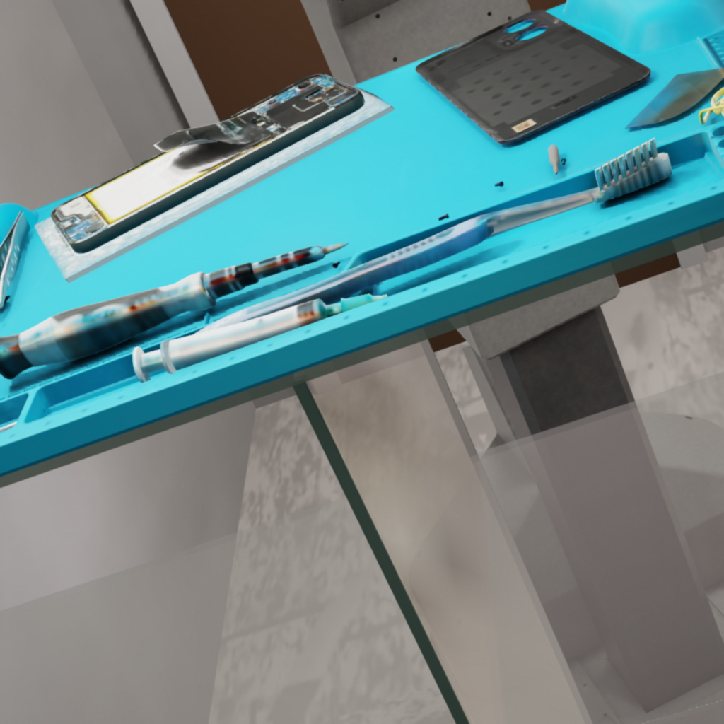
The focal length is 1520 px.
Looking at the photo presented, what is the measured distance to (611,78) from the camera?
2.266 feet

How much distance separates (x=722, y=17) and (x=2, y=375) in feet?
1.193

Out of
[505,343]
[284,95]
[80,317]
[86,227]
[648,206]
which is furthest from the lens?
[505,343]

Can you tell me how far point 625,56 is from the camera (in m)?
0.705

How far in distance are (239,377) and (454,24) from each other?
950 millimetres

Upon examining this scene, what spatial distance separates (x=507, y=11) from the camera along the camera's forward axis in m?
1.463

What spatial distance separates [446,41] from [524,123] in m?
0.801

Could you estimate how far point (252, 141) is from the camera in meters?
0.778

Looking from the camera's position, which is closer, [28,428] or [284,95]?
[28,428]

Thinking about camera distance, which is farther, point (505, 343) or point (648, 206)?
point (505, 343)

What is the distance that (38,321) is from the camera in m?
0.719

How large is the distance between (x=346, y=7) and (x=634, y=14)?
721 mm

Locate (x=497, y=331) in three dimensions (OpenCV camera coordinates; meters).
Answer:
(0.141, -0.031, 1.588)

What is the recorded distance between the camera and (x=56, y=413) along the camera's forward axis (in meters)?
0.595

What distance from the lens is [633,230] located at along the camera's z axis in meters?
0.544

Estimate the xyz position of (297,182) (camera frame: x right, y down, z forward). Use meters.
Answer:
(-0.032, -0.088, 0.744)

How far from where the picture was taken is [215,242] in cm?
71.7
